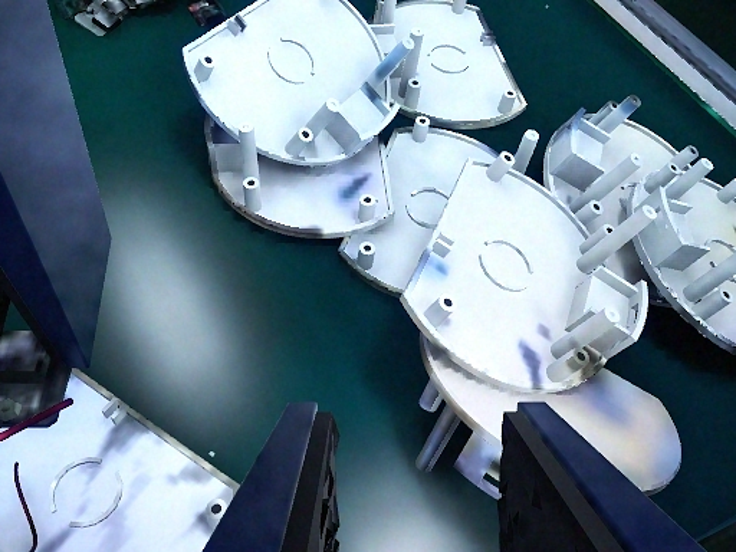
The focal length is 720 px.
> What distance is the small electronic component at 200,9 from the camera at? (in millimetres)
319 mm
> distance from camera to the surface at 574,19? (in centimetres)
35.5 cm
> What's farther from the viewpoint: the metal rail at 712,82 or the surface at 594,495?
the metal rail at 712,82
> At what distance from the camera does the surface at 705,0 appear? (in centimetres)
39.2 cm
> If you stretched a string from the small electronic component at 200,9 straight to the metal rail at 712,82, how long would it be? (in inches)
9.6 in
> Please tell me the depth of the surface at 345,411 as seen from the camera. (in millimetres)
225 mm
